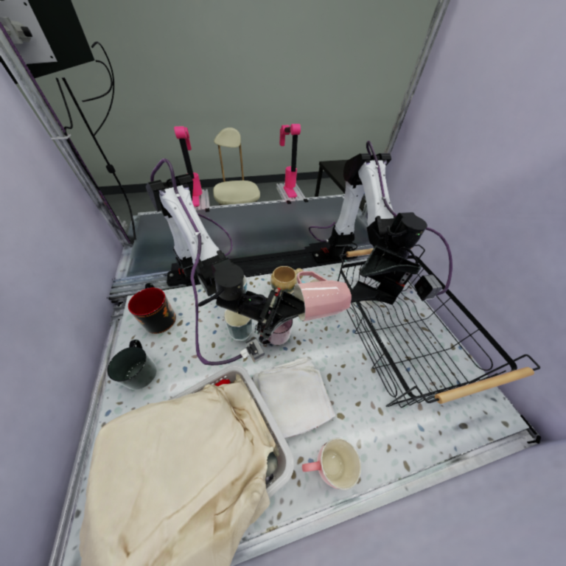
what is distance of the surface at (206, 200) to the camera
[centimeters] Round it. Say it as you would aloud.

One hundred twenty-nine centimetres

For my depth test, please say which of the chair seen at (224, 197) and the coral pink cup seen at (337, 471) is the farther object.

The chair

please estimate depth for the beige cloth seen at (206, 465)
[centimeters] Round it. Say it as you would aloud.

Forty-three centimetres

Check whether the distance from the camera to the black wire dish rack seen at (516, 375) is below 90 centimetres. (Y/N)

Y

